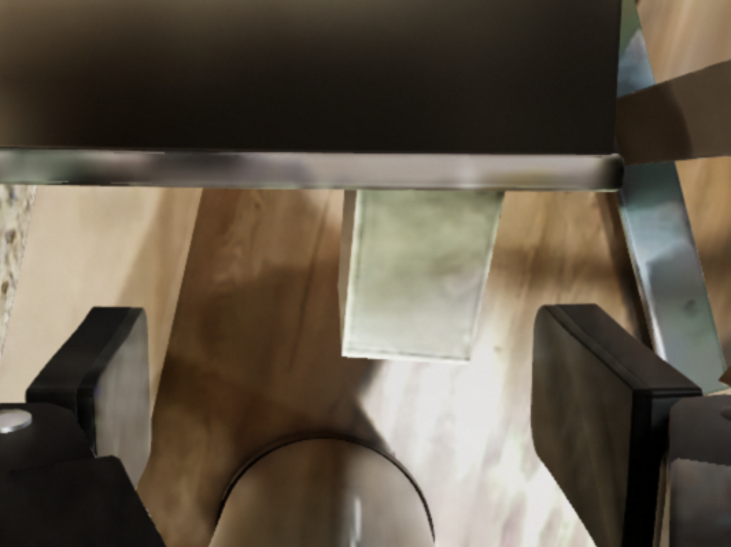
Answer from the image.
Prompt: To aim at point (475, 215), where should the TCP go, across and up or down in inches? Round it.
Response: 1 right and 1 up

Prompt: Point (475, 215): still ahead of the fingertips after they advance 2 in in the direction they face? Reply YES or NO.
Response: NO

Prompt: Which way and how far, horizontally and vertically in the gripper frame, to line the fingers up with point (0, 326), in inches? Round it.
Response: 6 left and 3 down

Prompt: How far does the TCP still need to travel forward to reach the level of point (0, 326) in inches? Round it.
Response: 11

